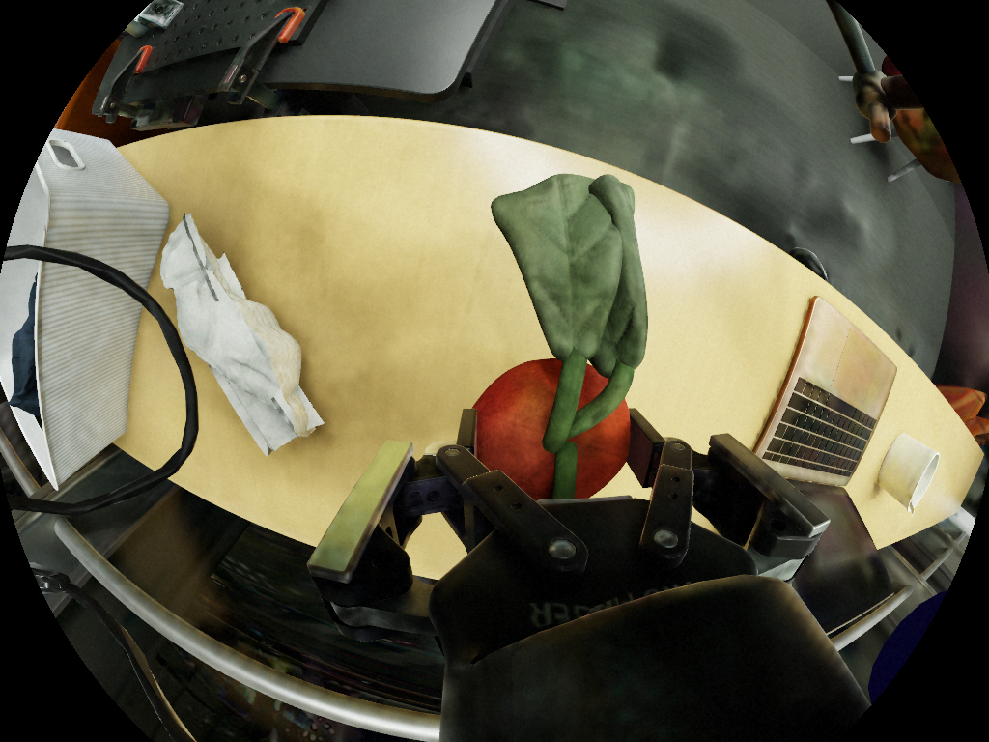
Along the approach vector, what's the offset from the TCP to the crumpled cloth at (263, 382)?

2.1 in.

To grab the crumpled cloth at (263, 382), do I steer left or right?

Left.

